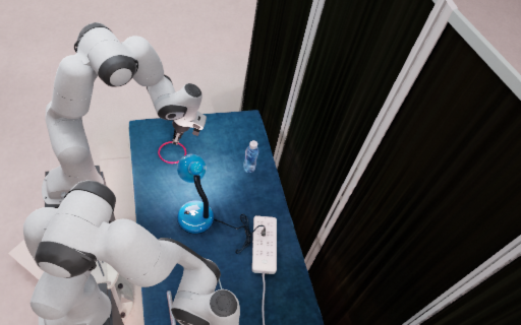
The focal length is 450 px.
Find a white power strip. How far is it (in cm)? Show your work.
Position in the image: (265, 257)
Endpoints: (252, 246), (276, 246)
Apparent span = 276 - 252 = 24 px
True span ≈ 9.2 cm
Distance = focal length * true span / apparent span = 450 * 9.2 / 24 = 172.5 cm
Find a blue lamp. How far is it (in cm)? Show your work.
Position in the image: (194, 165)
Endpoints: (195, 154), (195, 233)
Apparent span = 233 - 154 = 79 px
True span ≈ 30.4 cm
Distance = focal length * true span / apparent span = 450 * 30.4 / 79 = 173.2 cm
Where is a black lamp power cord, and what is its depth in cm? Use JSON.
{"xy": [244, 246], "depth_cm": 172.4}
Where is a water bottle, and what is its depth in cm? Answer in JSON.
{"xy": [252, 154], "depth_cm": 182.5}
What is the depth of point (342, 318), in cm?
200.5
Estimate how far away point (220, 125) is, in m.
2.064
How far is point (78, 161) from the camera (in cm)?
145.5
